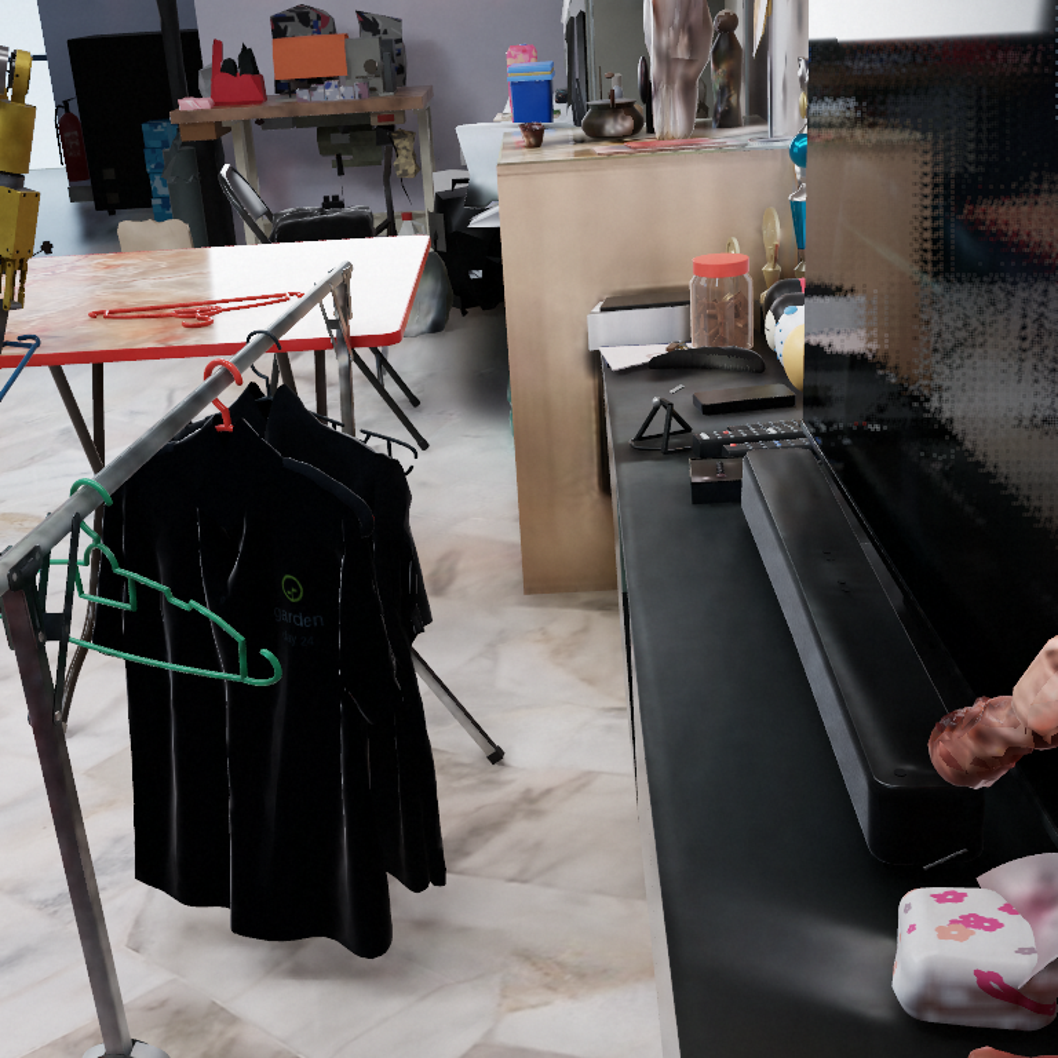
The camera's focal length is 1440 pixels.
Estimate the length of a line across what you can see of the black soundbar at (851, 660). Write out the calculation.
Actual size ≈ 11.0 cm
Edge pixels: (807, 677), (910, 639)
Size in pixels = √((910 - 807)² + (677 - 639)²) = 110 px
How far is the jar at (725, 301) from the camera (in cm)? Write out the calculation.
Actual size ≈ 11.0 cm
Edge pixels: (690, 301), (751, 301)
Size in pixels = 751 - 690 = 61 px
Distance from the camera = focal length × actual size / size in pixels = 1440 × 11.0 / 61 = 259.7 cm
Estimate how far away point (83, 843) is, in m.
1.216
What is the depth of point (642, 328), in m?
2.726
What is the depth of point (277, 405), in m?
1.804
